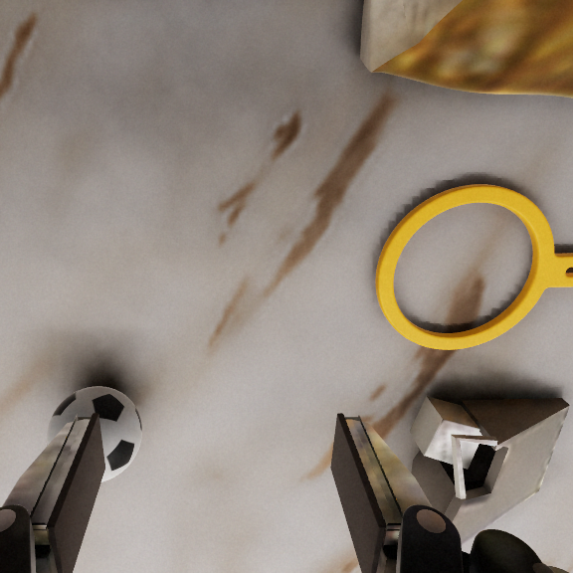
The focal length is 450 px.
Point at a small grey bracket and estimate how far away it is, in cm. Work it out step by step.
Pixel: (480, 502)
Edges: (411, 470), (546, 472)
Size in pixels = √((546 − 411)² + (472 − 470)²) = 135 px
Real size ≈ 5.6 cm
Distance from the camera = focal length × real size ÷ size in pixels = 450 × 5.6 ÷ 135 = 18.7 cm
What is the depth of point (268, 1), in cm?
12.9
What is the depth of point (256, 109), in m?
0.141
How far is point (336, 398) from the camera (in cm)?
18.3
